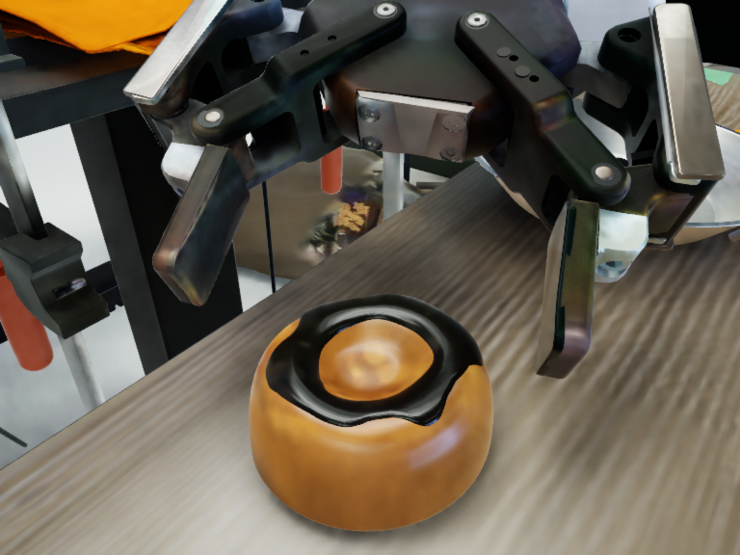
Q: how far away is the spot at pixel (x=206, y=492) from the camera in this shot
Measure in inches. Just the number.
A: 5.3
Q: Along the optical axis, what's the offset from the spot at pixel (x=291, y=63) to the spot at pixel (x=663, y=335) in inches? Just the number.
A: 1.3
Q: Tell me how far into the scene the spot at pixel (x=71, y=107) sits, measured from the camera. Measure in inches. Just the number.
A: 9.6
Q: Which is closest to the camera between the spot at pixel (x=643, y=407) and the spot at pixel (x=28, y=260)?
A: spot at pixel (x=643, y=407)
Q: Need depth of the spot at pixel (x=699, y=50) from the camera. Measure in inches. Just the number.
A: 5.7
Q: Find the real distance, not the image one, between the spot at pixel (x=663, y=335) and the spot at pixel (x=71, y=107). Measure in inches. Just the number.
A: 9.8
